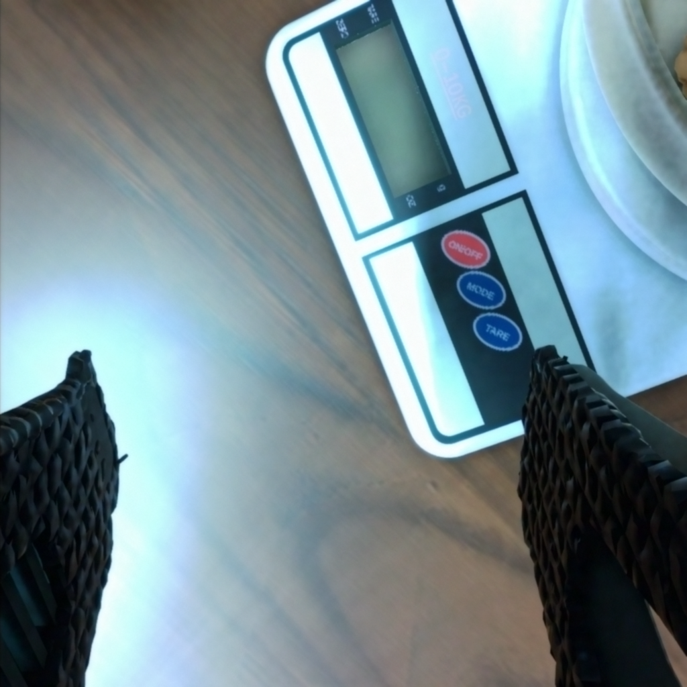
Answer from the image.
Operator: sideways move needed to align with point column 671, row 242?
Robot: right by 9.9 centimetres
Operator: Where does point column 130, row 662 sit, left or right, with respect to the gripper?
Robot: left
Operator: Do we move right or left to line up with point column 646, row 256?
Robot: right
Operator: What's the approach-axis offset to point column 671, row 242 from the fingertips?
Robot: 10.5 centimetres
